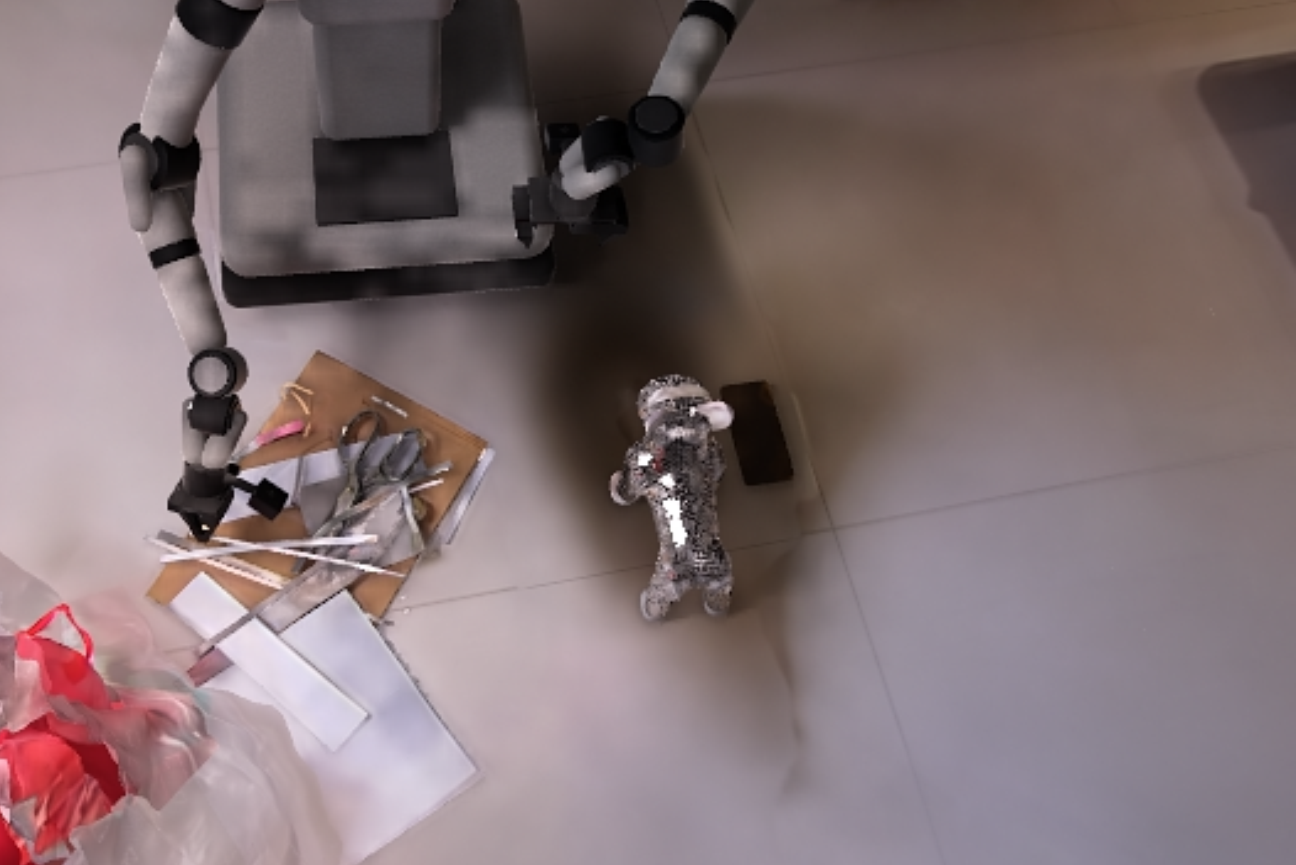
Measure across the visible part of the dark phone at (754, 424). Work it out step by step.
Actual size ≈ 15.9 cm
Edges: (743, 382), (770, 482)
Apparent size = sqrt((770 - 743)^2 + (482 - 382)^2) = 104 px
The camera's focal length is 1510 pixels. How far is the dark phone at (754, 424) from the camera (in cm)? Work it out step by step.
Depth = focal length * actual size / apparent size = 1510 * 15.9 / 104 = 230.9 cm
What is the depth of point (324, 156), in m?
2.162
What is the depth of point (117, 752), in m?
1.794
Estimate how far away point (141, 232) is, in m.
1.896
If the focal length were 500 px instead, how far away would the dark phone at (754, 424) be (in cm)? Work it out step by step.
Depth = focal length * actual size / apparent size = 500 * 15.9 / 104 = 76.4 cm
